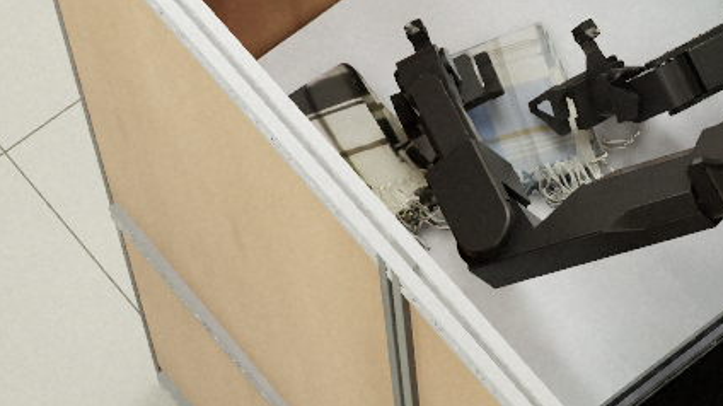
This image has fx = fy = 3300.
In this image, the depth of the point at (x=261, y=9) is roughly four hundred fifty centimetres.
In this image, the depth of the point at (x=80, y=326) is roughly five hundred twenty-six centimetres.
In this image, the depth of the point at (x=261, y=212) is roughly three hundred eighty-four centimetres.
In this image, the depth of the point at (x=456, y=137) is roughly four hundred twenty-three centimetres.
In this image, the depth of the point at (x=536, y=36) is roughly four hundred fifty-five centimetres.
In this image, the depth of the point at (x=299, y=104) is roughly four hundred fifty centimetres.
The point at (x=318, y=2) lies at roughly four hundred sixty centimetres from the camera.
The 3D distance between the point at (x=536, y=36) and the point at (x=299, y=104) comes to thirty-four centimetres.
